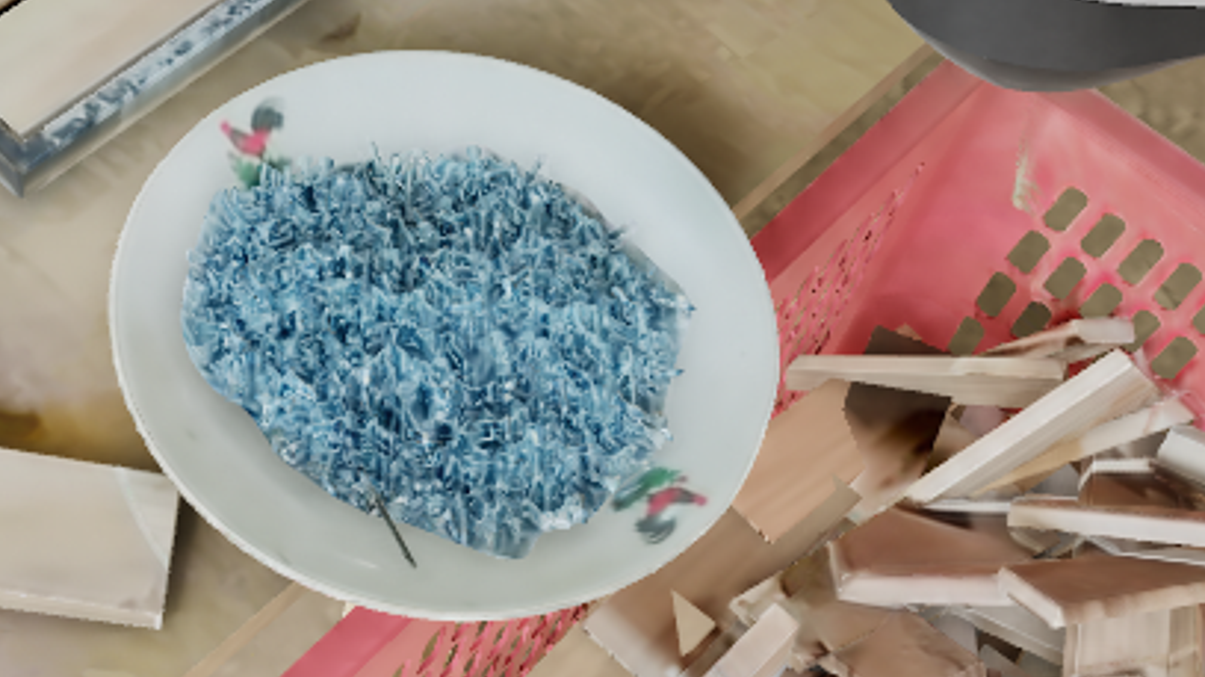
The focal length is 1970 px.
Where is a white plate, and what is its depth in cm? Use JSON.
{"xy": [149, 344], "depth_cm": 62.8}
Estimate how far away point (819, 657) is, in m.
0.842
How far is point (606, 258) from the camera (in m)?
0.662
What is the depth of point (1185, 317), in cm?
86.3
